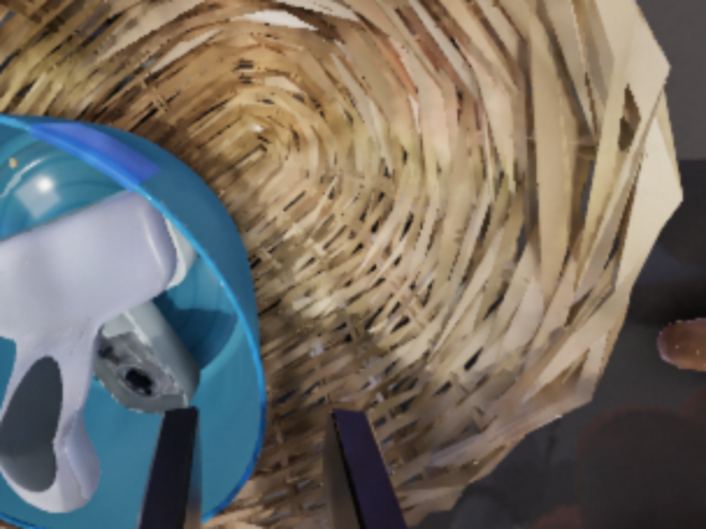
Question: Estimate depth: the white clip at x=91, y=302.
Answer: 100 mm.

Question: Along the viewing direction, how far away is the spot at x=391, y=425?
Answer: 113 mm.

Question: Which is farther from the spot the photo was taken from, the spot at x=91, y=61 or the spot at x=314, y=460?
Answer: The spot at x=314, y=460.

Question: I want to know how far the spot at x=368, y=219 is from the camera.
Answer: 133 mm.

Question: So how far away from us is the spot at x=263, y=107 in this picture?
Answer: 121 mm.

